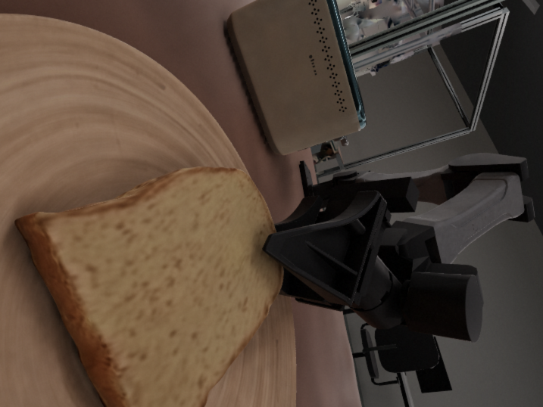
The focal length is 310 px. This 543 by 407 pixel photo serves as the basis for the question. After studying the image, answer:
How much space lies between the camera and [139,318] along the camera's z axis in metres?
0.134

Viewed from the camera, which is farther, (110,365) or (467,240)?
(467,240)

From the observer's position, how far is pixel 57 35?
0.136 m

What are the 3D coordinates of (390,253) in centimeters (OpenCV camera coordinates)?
(13.2, 5.6, 34.4)

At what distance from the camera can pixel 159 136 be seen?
0.213 m

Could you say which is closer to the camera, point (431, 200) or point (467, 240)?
point (467, 240)

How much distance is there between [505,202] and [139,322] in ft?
1.541

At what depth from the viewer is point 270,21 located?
47.7 cm

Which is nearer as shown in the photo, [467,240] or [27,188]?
[27,188]

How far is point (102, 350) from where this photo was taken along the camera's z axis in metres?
0.123

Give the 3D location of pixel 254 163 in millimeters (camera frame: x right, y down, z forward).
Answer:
(-25, -60, 474)

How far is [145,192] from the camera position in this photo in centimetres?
14.8

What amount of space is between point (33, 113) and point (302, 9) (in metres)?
0.439

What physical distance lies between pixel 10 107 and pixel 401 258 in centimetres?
33.7

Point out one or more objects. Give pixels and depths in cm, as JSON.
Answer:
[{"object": "bread slice", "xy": [191, 298], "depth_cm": 15.9}]

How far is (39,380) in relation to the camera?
11.7 centimetres

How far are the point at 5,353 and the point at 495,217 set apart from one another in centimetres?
49.3

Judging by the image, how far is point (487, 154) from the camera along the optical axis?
1.638 ft
